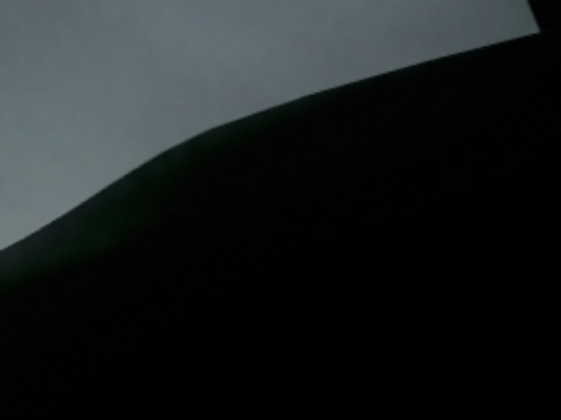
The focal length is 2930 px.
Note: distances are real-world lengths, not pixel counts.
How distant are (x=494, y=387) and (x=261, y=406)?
7.0 centimetres

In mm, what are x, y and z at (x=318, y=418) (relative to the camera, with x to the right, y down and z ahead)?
(11, 59, 832)

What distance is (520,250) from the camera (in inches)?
35.81

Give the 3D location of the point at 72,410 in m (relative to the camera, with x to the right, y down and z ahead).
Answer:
(-0.063, 0.061, 0.885)

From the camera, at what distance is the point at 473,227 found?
0.934m

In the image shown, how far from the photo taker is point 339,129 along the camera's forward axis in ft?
3.422

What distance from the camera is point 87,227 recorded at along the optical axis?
1.017 m

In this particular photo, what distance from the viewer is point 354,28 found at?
124.5cm

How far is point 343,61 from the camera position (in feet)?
4.108

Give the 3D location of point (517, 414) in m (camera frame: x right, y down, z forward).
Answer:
(0.065, 0.056, 0.804)

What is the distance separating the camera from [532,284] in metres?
0.887

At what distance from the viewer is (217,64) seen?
126.5cm

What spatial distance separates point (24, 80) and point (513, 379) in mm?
503

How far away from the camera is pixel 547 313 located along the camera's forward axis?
2.834 ft

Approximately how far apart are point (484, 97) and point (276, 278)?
14.5cm
